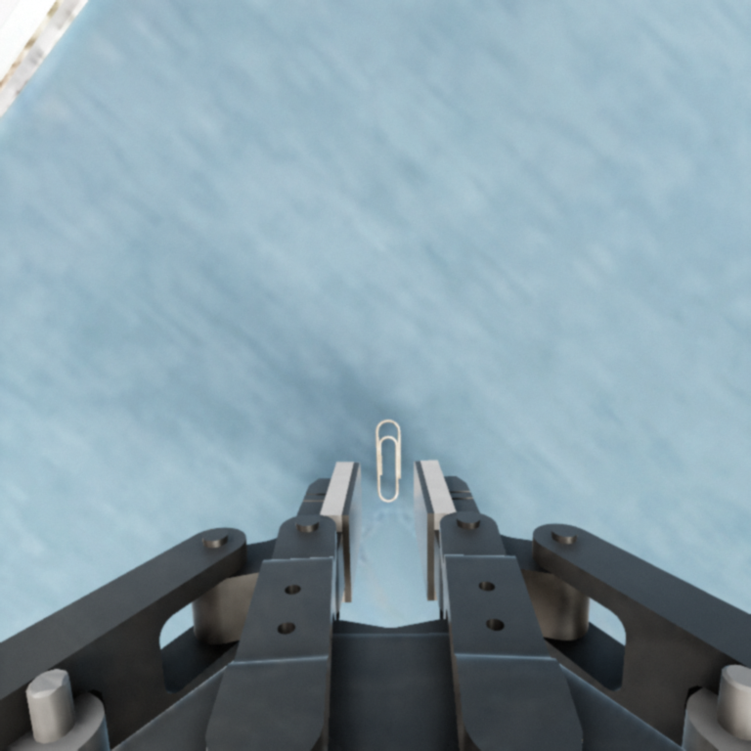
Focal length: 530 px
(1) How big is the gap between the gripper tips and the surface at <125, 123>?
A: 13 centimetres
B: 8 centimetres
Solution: A
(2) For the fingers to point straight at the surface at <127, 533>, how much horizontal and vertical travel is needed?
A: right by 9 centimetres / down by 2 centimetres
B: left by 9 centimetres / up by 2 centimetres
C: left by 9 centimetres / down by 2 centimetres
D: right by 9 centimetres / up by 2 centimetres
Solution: C
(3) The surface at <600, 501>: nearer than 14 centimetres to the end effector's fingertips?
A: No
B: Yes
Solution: B
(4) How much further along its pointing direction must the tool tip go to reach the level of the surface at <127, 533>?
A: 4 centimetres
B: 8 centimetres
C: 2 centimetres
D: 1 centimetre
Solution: C
